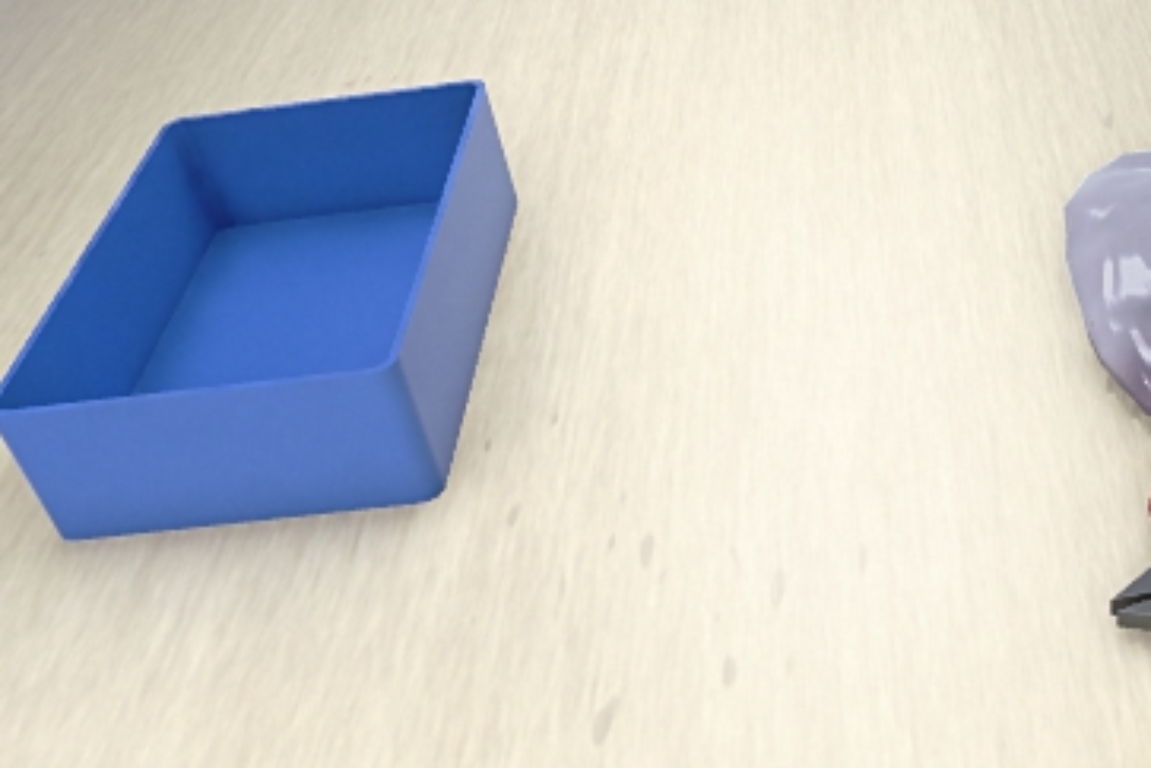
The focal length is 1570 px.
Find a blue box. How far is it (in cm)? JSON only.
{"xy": [277, 258], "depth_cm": 67.4}
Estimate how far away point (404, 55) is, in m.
0.825
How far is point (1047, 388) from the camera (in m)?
0.542
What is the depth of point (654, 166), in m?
0.698
